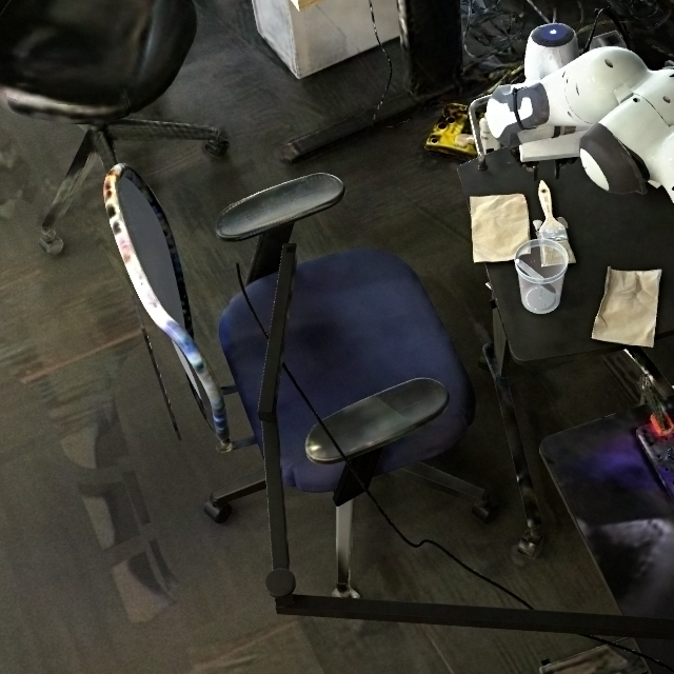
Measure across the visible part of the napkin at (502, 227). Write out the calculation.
Physical span ≈ 10.5 cm
Opposite edges: (471, 230), (528, 226)
Span in pixels = √((528 - 471)² + (230 - 226)²) = 57 px
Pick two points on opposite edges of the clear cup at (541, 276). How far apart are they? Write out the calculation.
Physical span ≈ 13.2 cm
Opposite edges: (541, 239), (541, 313)
Span in pixels = 313 - 239 = 74 px
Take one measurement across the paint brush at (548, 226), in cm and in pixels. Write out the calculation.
Physical span ≈ 6.0 cm
Opposite edges: (536, 233), (563, 218)
Span in pixels = √((563 - 536)² + (233 - 218)²) = 31 px
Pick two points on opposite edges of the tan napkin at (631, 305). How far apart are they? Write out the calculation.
Physical span ≈ 9.7 cm
Opposite edges: (601, 302), (657, 308)
Span in pixels = √((657 - 601)² + (308 - 302)²) = 56 px
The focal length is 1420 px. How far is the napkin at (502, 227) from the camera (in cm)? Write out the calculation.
Depth = focal length · physical span / span in pixels = 1420 · 10.5 / 57 = 261.6 cm
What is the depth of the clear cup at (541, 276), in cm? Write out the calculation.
Depth = focal length · physical span / span in pixels = 1420 · 13.2 / 74 = 253.3 cm
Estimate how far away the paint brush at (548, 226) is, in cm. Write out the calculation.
Depth = focal length · physical span / span in pixels = 1420 · 6.0 / 31 = 274.8 cm
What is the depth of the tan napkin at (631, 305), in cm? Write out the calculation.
Depth = focal length · physical span / span in pixels = 1420 · 9.7 / 56 = 246.0 cm
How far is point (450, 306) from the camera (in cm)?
346.5
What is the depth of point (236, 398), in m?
3.364
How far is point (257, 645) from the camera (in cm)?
297.3
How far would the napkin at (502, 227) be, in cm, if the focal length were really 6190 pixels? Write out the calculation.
Depth = focal length · physical span / span in pixels = 6190 · 10.5 / 57 = 1140.3 cm
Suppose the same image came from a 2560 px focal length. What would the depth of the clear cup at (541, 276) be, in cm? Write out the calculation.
Depth = focal length · physical span / span in pixels = 2560 · 13.2 / 74 = 456.6 cm
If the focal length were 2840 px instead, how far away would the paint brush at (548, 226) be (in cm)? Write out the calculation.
Depth = focal length · physical span / span in pixels = 2840 · 6.0 / 31 = 549.7 cm
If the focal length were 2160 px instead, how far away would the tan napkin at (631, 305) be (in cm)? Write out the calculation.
Depth = focal length · physical span / span in pixels = 2160 · 9.7 / 56 = 374.1 cm
